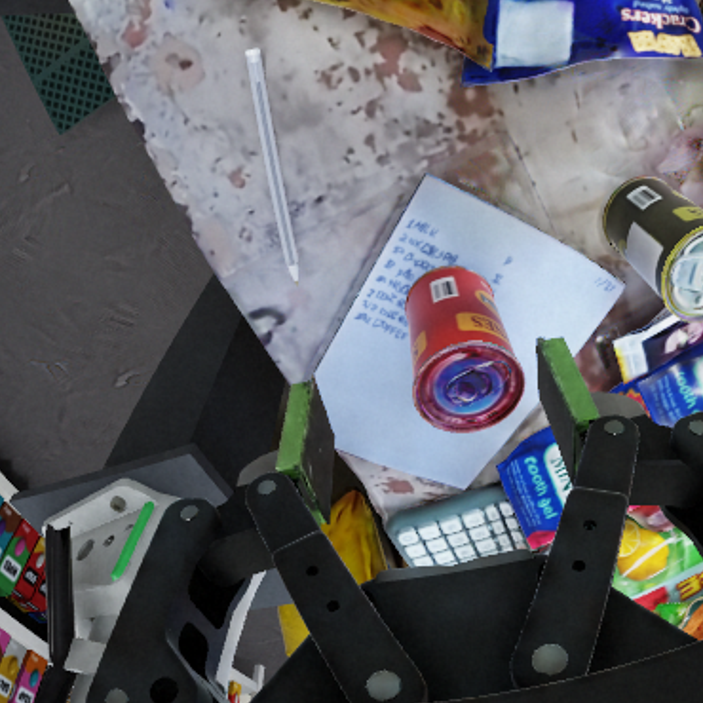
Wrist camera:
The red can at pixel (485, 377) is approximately 2.0 inches in width.
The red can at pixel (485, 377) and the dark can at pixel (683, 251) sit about 4.5 inches from each other.
